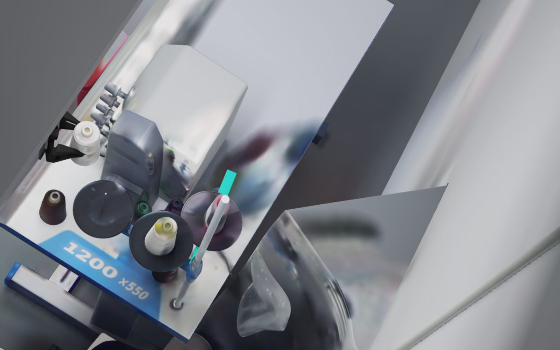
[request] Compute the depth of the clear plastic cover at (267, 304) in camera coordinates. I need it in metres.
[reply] 2.68 m
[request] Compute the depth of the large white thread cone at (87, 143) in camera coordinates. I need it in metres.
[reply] 2.55 m
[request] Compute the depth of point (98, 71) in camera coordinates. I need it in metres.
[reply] 3.54 m
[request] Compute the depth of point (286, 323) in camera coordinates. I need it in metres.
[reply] 2.66 m
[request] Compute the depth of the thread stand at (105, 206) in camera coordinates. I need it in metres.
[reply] 2.62 m
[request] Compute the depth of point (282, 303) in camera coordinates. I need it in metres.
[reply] 2.66 m
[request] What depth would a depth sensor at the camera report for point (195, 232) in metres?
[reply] 2.66 m
